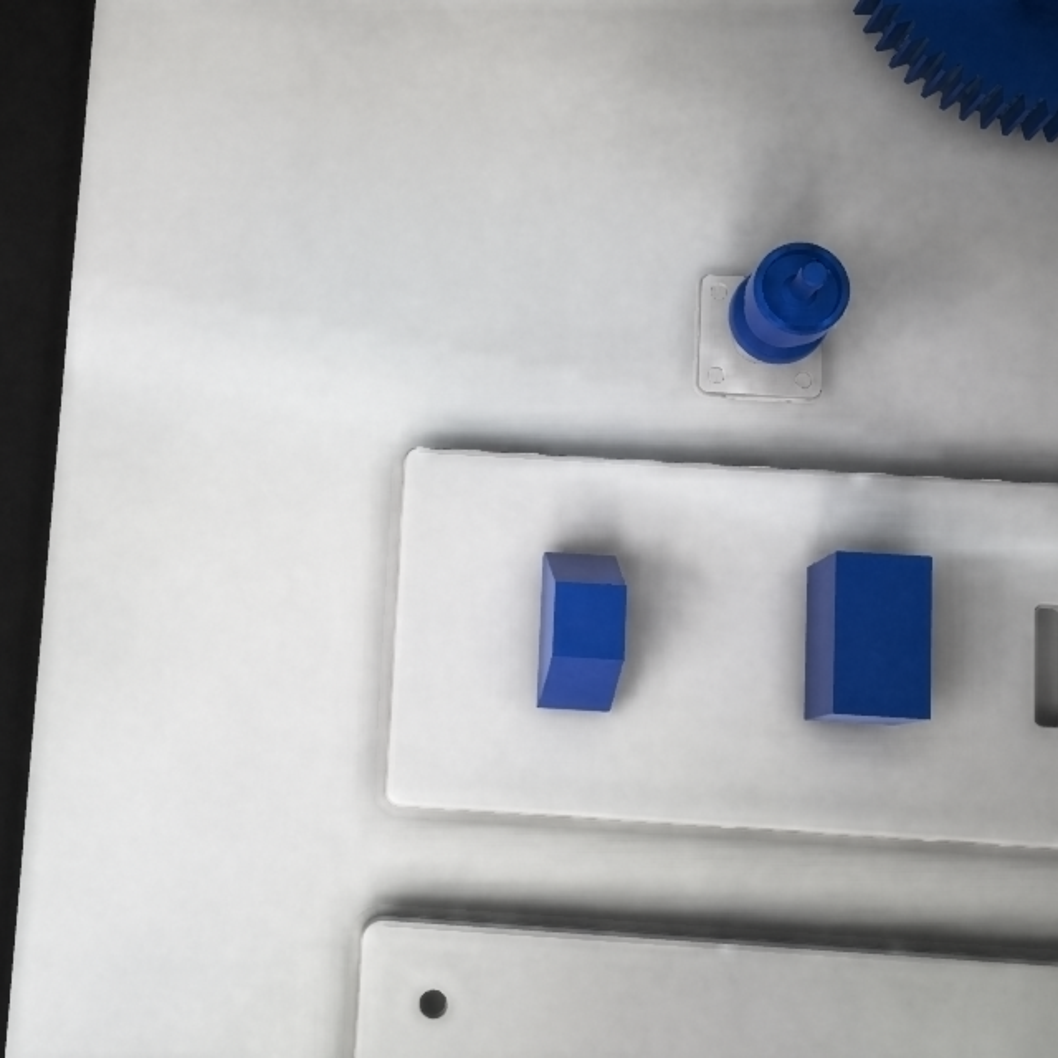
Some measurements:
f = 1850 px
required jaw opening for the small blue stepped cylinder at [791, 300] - 1.8 cm
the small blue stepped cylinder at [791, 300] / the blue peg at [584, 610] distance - 4.9 cm
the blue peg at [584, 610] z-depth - 23.9 cm
